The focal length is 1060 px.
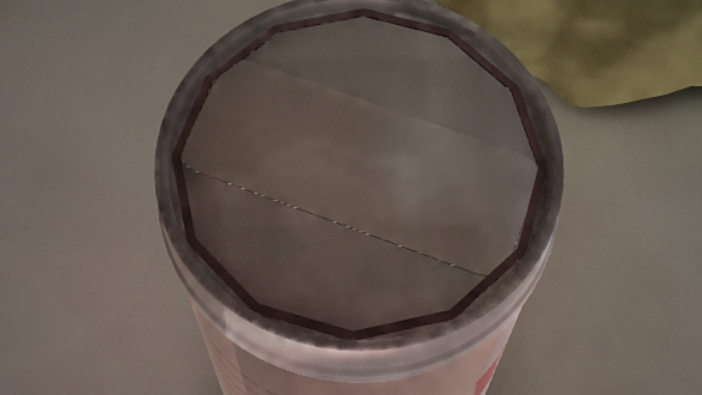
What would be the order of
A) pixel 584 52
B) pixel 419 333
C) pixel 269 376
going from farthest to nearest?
1. pixel 584 52
2. pixel 269 376
3. pixel 419 333

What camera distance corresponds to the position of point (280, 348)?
157 mm

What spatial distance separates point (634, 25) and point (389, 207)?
175 mm

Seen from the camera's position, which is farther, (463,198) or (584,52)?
(584,52)

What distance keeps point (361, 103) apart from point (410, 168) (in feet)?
0.047

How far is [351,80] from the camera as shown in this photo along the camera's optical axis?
0.575ft

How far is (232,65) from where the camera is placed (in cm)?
17.6

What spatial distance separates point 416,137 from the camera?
0.558ft

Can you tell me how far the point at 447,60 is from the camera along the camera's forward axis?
0.581 feet

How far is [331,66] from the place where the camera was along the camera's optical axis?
6.95 inches

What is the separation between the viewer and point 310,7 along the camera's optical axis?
180 mm

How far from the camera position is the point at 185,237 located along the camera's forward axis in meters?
0.162

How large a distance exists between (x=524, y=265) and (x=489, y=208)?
11mm

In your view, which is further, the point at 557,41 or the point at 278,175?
the point at 557,41

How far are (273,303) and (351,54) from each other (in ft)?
0.151

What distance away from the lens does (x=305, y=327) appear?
15.6cm

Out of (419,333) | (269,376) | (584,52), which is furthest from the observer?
(584,52)

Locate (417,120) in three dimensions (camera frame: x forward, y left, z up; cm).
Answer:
(17.2, -1.1, 1.2)

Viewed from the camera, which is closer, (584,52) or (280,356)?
(280,356)

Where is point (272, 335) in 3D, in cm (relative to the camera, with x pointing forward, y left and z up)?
(15.4, 1.1, -2.0)

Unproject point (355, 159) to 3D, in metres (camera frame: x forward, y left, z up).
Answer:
(0.168, -0.001, 0.006)
